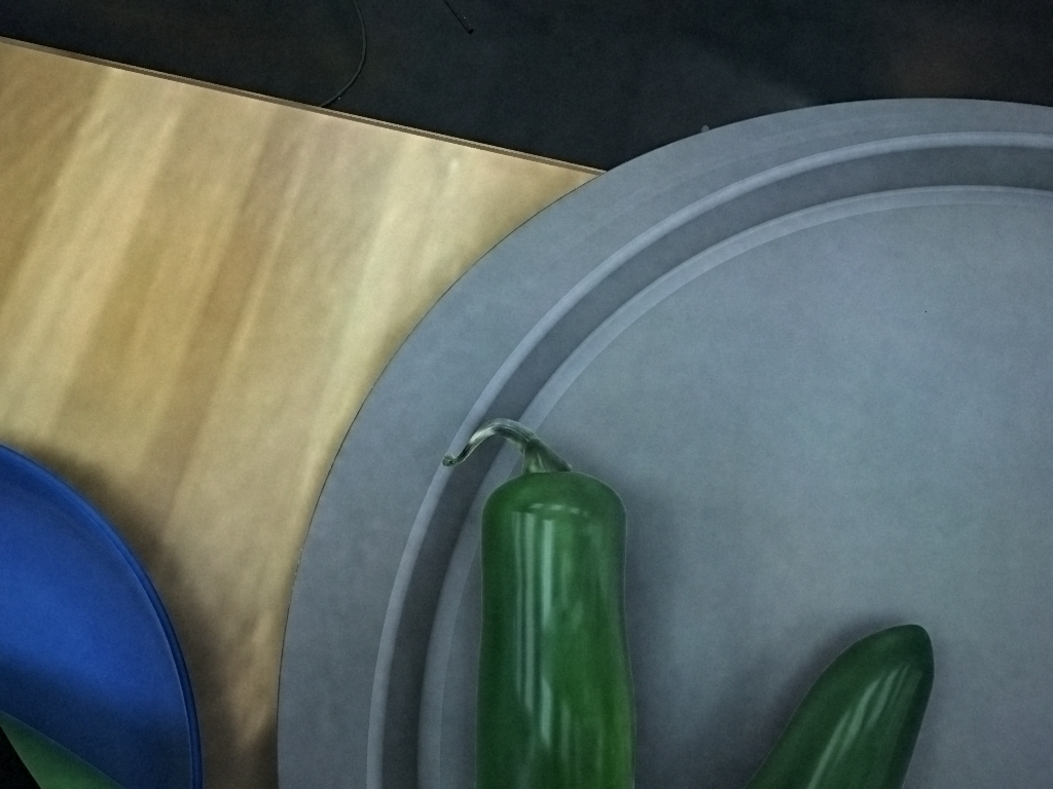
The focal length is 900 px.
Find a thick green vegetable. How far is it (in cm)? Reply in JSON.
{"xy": [570, 631], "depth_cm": 18.6}
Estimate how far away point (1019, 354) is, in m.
0.238
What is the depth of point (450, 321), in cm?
23.4
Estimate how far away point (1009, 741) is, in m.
0.213
